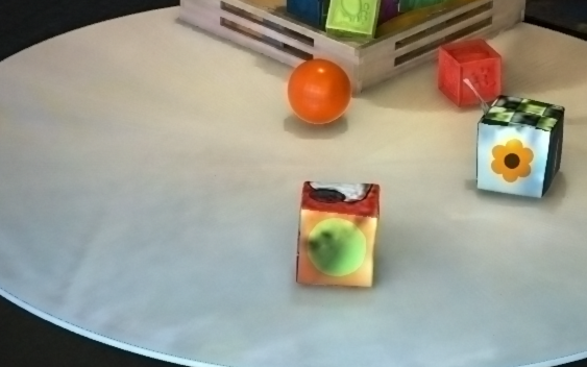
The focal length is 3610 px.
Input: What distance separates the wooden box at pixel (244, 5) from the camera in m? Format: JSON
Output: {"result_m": 4.16}
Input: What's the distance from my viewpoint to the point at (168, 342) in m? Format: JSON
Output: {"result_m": 3.55}
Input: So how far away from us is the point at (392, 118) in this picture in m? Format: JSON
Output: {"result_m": 4.03}
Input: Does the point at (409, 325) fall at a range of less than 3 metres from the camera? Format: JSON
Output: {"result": false}
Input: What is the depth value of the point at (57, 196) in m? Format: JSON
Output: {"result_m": 3.83}
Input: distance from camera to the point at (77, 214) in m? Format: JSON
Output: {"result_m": 3.79}
